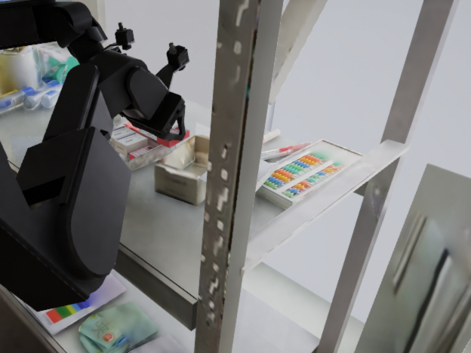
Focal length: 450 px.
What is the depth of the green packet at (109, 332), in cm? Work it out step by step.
Actual size ~ 17.4 cm
Edge pixels: (84, 349), (143, 311)
Size in the image = sqrt((143 - 84)**2 + (349 - 311)**2) = 70 px
Distance from the camera = focal length * actual size / size in the image = 450 * 17.4 / 70 = 111.9 cm
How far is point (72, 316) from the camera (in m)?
1.16
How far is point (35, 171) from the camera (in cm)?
47.7
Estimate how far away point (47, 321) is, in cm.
114.6
